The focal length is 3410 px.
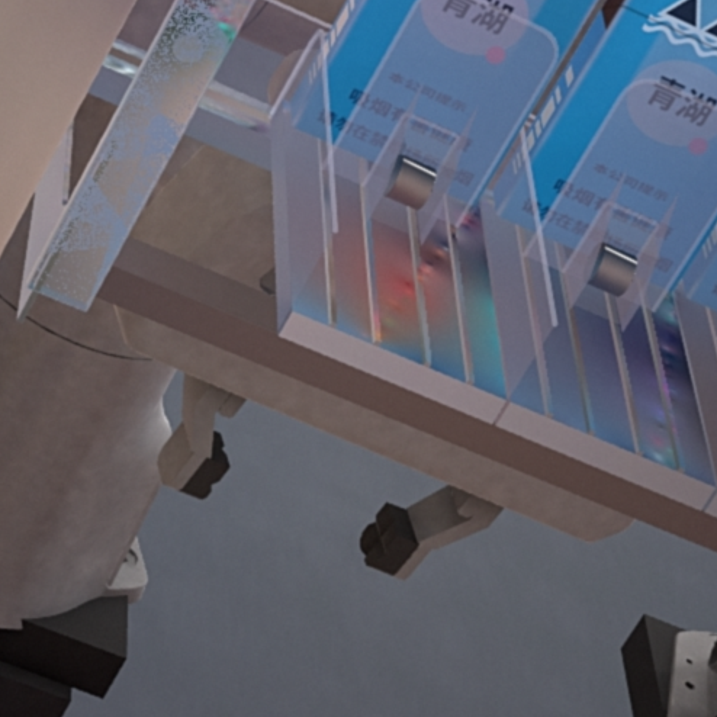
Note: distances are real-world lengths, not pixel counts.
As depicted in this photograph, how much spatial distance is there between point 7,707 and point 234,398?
45.9 centimetres

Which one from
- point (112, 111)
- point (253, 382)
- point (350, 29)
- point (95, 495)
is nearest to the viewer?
point (350, 29)

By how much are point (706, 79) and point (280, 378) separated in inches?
8.39

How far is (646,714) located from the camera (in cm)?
169.8

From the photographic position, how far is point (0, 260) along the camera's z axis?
141.9 cm

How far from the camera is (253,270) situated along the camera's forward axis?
103.8 cm

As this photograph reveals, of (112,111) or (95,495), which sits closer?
(112,111)

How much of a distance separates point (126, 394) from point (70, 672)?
139 mm

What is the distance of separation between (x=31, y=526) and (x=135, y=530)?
0.221ft

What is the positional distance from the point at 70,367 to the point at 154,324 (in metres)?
0.389

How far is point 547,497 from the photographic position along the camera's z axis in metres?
1.118

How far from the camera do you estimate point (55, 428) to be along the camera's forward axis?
144.1 centimetres

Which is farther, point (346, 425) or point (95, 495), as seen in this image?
point (95, 495)

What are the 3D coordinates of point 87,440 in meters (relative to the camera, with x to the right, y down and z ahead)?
(-0.115, 0.035, 1.451)

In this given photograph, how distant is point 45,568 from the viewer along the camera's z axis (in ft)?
4.859

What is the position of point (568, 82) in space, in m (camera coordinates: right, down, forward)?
(0.056, -0.074, 0.911)

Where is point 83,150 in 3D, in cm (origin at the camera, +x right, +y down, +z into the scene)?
(-11.1, -8.4, 138.2)

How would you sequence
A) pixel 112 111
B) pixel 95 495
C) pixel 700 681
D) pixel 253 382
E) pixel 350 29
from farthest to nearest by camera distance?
pixel 700 681 → pixel 95 495 → pixel 112 111 → pixel 253 382 → pixel 350 29

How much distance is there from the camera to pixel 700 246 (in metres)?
0.933

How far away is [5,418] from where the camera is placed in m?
1.438

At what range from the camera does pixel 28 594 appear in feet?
4.862

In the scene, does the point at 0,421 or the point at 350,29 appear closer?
the point at 350,29

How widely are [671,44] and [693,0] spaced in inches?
0.54
